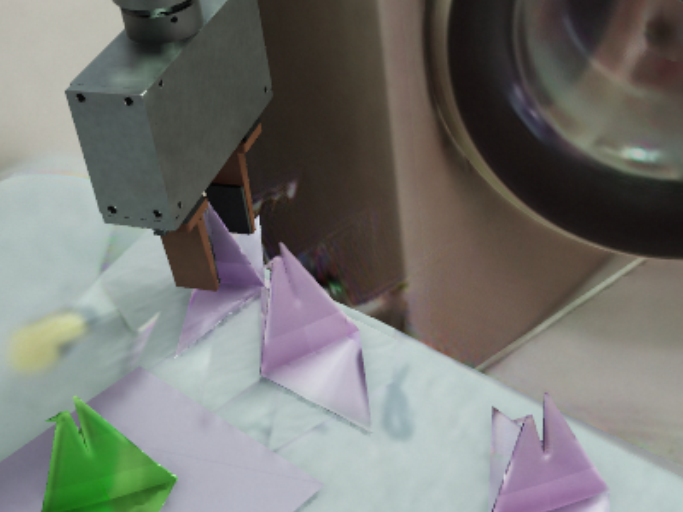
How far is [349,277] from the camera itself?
1.325 metres

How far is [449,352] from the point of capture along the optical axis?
1.329 m

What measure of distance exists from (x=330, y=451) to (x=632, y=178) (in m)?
0.611

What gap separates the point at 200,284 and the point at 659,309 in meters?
0.856

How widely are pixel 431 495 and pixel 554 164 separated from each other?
608mm

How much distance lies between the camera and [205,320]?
0.726m

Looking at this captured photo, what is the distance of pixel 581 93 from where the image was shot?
1147mm

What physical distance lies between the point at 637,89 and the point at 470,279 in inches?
10.79

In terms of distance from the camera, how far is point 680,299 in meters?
1.445

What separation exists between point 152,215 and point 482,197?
0.660 m

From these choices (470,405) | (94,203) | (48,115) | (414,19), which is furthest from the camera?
(414,19)

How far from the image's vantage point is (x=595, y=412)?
131.0cm

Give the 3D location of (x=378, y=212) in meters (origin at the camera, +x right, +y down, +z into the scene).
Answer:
(0.037, -0.044, 1.209)

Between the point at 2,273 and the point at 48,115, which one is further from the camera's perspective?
the point at 48,115

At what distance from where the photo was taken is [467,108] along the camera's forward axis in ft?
3.729

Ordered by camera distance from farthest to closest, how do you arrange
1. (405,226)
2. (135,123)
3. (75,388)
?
(405,226), (75,388), (135,123)

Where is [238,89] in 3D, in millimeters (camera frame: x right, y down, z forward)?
(-59, -96, 697)

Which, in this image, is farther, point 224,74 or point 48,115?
point 48,115

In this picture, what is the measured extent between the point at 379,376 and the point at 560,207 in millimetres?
557

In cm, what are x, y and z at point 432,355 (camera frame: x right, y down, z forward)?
(5.2, 5.7, 68.0)

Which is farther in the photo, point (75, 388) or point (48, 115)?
point (48, 115)

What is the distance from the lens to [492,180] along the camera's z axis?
3.904 ft

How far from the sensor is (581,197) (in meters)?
1.164
